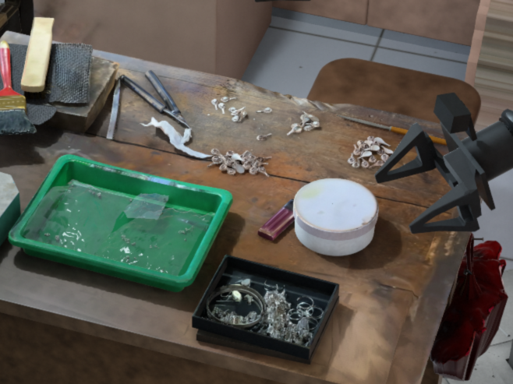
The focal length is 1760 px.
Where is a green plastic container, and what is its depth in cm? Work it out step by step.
Location: (211, 205)
Edges: (32, 199), (212, 244)
Size in pixels = √((212 − 32)² + (244 − 199)²) = 186 px
Physical size ≈ 23.8 cm
Depth = focal length × physical size / size in pixels = 1760 × 23.8 / 186 = 225.2 cm
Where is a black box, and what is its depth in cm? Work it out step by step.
Location: (323, 290)
Edges: (206, 289), (325, 322)
Size in pixels = √((325 − 206)² + (322 − 289)²) = 123 px
Physical size ≈ 14.9 cm
Depth = focal length × physical size / size in pixels = 1760 × 14.9 / 123 = 213.2 cm
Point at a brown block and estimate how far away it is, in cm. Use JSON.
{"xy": [71, 121], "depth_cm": 233.9}
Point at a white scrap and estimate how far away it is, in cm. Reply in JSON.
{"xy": [172, 134], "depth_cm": 232.9}
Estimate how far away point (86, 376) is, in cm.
218.2
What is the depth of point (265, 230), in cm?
219.3
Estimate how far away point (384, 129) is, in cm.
236.6
